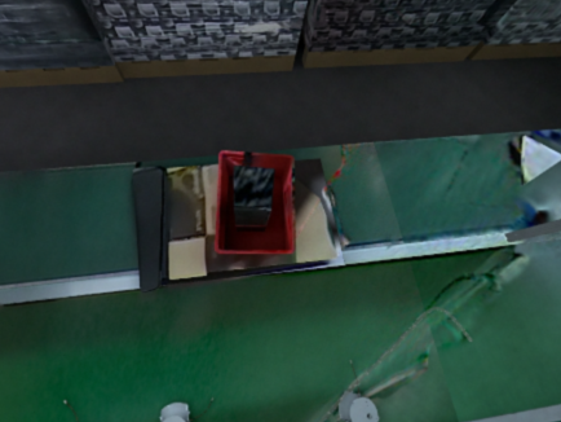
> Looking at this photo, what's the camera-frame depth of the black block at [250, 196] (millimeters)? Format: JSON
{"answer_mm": 593}
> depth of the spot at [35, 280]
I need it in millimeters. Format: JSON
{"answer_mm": 691}
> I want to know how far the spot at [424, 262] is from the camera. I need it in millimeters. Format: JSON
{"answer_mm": 848}
